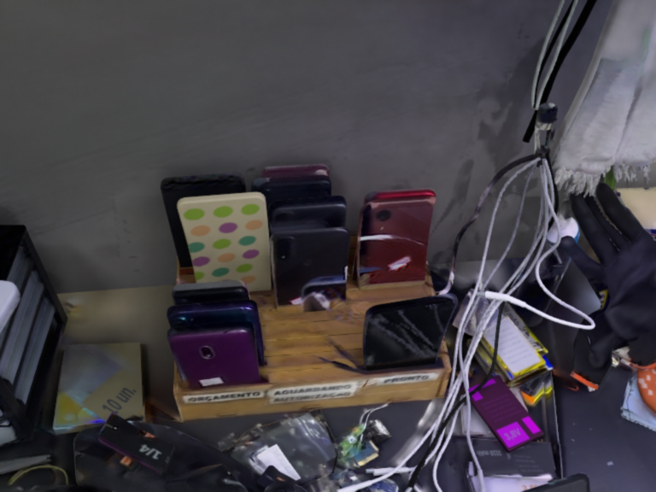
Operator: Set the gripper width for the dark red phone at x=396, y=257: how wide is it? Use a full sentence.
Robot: To grasp the dark red phone at x=396, y=257, the gripper must open about 76 millimetres.
